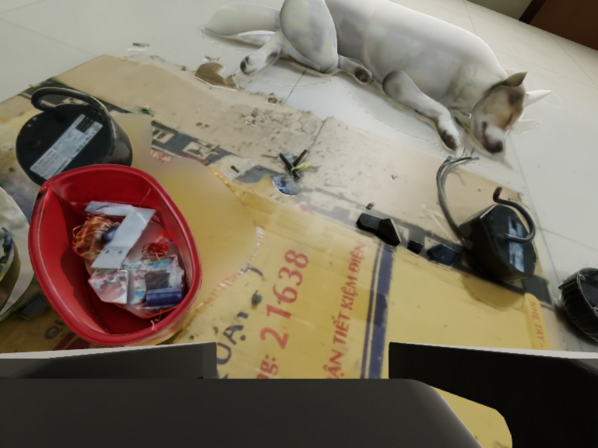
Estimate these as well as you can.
the capacitor at [153, 298] or the black round housing at [70, 133] farther away ... the black round housing
the spot at [586, 281] or the spot at [507, 102] farther away ... the spot at [507, 102]
the spot at [591, 283] or the spot at [435, 378] farther away ... the spot at [591, 283]
the spot at [332, 147] or the spot at [553, 190] farther away ... the spot at [553, 190]
distance camera to the spot at [533, 155] ... 81.0 centimeters
point-to-point distance the capacitor at [153, 298]–the spot at [586, 281] ... 68.0 centimeters
